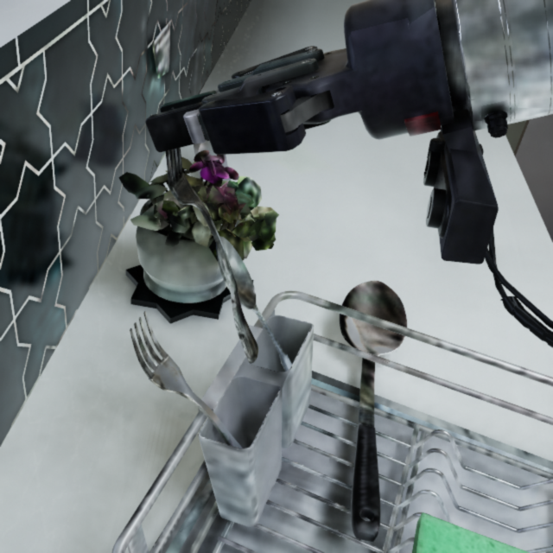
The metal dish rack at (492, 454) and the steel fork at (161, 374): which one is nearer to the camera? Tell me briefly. The steel fork, by the look of it.
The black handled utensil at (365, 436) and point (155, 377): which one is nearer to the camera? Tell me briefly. Point (155, 377), by the look of it.
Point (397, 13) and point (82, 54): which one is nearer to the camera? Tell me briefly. Point (397, 13), by the look of it.
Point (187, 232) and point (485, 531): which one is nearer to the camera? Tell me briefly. Point (485, 531), by the look of it.
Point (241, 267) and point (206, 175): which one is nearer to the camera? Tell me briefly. Point (241, 267), by the look of it.
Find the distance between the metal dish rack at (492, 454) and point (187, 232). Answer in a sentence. My estimate is 381 millimeters.
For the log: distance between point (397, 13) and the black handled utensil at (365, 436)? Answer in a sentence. It's about 395 millimeters.
